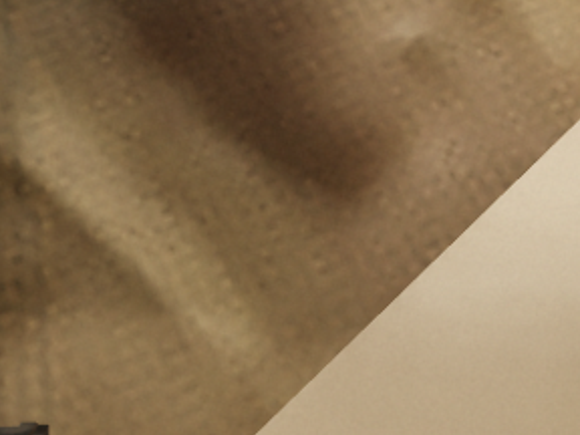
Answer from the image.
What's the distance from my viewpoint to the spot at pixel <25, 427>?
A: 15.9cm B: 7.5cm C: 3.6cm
B: 7.5cm
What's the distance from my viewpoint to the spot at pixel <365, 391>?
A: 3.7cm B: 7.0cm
B: 7.0cm
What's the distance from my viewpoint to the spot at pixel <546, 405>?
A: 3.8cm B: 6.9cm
B: 6.9cm
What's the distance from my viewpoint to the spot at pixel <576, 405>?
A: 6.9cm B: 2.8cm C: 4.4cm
A: 6.9cm
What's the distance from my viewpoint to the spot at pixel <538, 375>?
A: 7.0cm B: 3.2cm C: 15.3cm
A: 7.0cm
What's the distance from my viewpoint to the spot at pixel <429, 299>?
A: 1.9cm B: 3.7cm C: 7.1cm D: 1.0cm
C: 7.1cm
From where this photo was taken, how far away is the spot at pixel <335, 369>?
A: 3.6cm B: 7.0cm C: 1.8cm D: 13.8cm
B: 7.0cm
